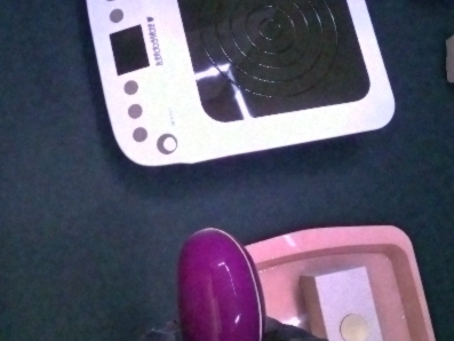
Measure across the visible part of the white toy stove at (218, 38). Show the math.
True span ≈ 18.2 cm
Edges: (97, 61), (368, 11)
Apparent span = √((368 − 97)² + (61 − 11)²) = 276 px
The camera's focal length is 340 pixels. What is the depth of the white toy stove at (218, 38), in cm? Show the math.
Depth = focal length × true span ÷ apparent span = 340 × 18.2 ÷ 276 = 22.4 cm
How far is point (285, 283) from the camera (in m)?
0.231
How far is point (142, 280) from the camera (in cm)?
22.0
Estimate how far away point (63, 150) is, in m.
0.223
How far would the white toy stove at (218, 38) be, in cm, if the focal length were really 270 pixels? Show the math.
Depth = focal length × true span ÷ apparent span = 270 × 18.2 ÷ 276 = 17.8 cm
